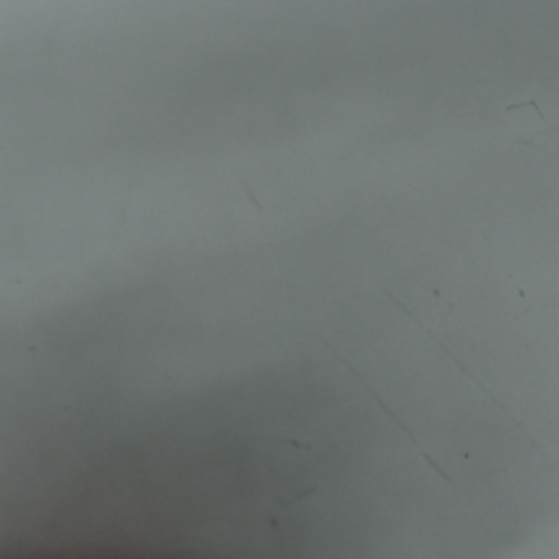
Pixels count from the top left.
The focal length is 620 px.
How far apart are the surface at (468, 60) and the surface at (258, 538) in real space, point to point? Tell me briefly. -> Roughly 7 inches in a straight line.
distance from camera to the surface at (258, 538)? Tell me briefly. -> 5 inches or so.
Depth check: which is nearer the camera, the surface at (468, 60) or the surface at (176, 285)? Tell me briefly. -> the surface at (176, 285)
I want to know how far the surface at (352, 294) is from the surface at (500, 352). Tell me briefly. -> It comes to 2 inches.
